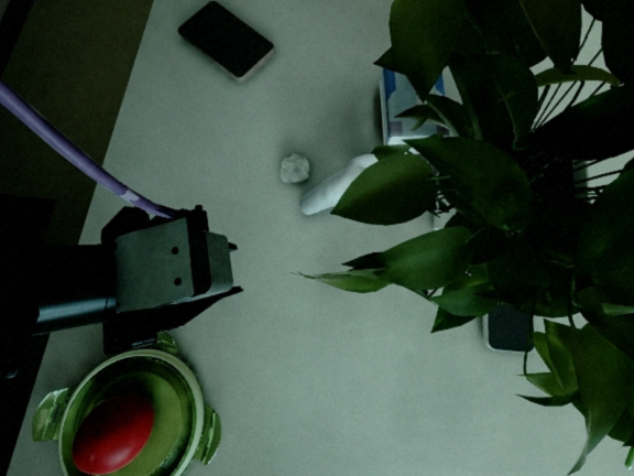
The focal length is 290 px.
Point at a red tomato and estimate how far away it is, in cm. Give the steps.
Pixel: (129, 434)
Edge pixels: (90, 411), (135, 456)
Size in the image = sqrt((135 - 90)**2 + (456 - 411)**2) = 64 px
Actual size ~ 6.7 cm
Depth = focal length * actual size / size in the image = 290 * 6.7 / 64 = 30.4 cm
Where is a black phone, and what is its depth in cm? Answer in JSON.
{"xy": [207, 33], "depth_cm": 47.5}
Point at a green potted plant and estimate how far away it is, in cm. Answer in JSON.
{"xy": [506, 235], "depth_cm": 22.4}
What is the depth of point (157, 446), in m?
0.342
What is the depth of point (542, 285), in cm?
24.6
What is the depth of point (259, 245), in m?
0.410
